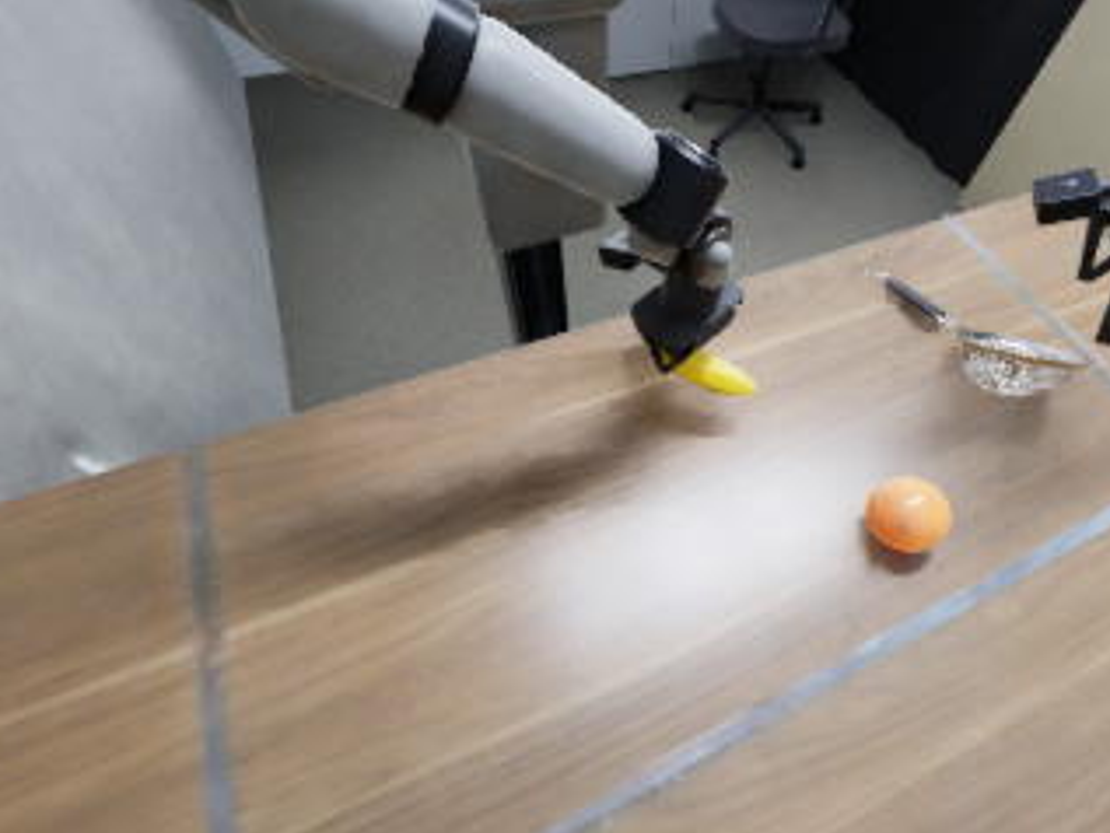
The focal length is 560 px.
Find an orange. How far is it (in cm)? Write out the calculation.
Pixel: (905, 509)
Opposite edges: (896, 549), (919, 479)
Span in pixels = √((919 - 896)² + (549 - 479)²) = 74 px
Actual span ≈ 7.1 cm
Distance from the camera = focal length × actual span / span in pixels = 560 × 7.1 / 74 = 53.7 cm
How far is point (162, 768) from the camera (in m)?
0.444
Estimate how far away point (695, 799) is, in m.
0.453
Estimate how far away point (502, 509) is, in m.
0.574
